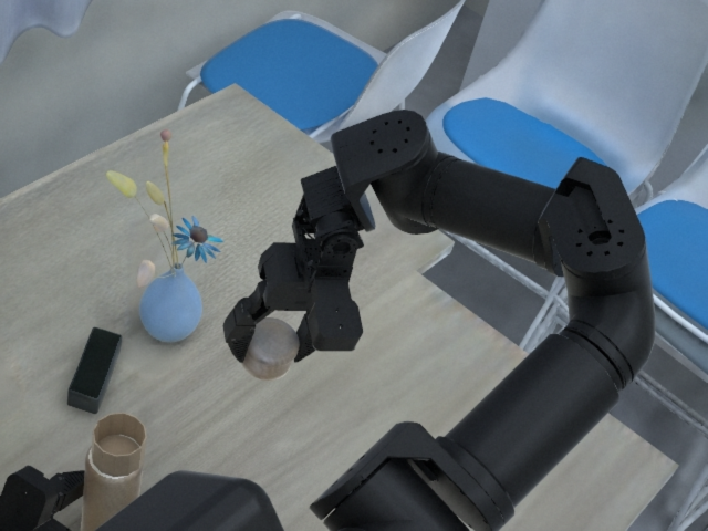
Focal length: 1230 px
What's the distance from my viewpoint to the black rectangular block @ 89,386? 1.59 m
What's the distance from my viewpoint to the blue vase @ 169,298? 1.64 m
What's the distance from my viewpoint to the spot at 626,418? 2.84 m
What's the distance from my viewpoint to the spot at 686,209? 2.47 m
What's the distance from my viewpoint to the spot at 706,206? 2.50 m
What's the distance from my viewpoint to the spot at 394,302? 1.86 m
